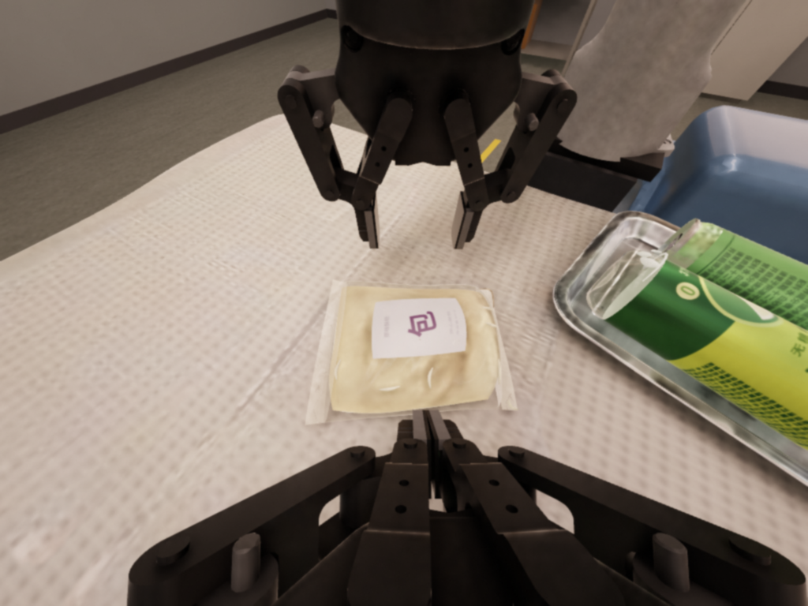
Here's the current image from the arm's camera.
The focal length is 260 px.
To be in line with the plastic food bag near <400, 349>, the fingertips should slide 0.5 inches to the left.
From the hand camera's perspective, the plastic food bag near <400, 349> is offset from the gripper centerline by 1.5 inches up.
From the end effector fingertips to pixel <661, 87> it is 17.2 inches.
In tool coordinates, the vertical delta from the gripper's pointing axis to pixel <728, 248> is 4.4 inches up.
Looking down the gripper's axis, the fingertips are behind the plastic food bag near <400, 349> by 1.3 inches.
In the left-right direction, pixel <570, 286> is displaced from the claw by 5.2 inches to the right.
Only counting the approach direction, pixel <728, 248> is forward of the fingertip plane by 2.4 inches.
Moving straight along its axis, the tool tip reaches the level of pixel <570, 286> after 3.5 inches.
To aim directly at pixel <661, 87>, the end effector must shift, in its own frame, up.
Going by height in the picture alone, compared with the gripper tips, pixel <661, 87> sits higher.
